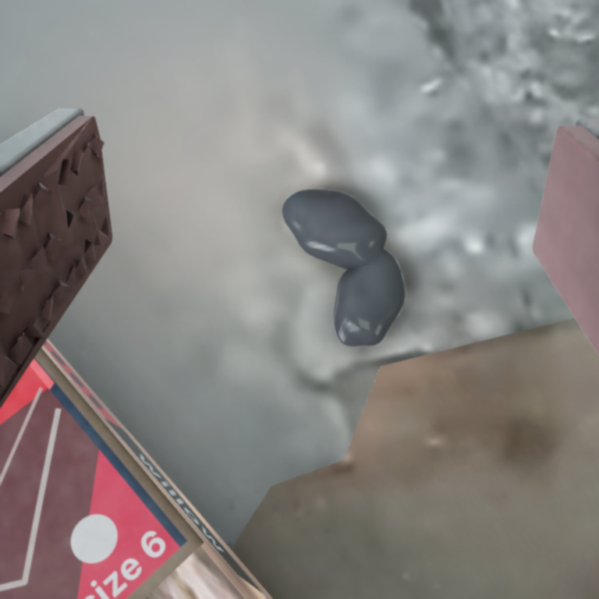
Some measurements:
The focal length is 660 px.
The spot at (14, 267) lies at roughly 68 mm from the camera.
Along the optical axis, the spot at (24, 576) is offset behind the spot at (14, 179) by 190 mm.
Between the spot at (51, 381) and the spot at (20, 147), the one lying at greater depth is the spot at (51, 381).
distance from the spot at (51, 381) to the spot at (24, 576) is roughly 77 mm
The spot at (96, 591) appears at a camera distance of 257 mm.
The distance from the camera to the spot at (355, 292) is 330 mm.
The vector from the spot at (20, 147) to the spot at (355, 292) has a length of 262 mm.
